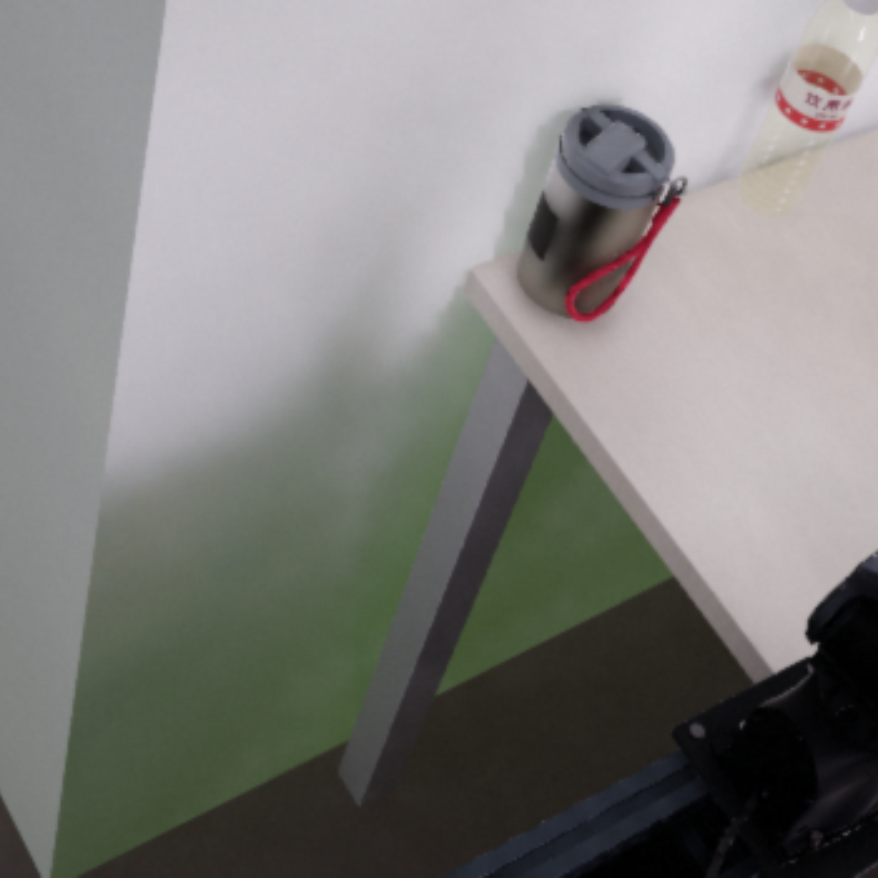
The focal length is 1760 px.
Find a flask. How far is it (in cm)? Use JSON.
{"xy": [580, 209], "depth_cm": 117.3}
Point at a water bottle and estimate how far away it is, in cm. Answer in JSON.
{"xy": [786, 134], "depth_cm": 132.2}
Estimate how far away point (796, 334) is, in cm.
130.5
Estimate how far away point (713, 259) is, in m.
1.334
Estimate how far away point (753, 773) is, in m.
0.967
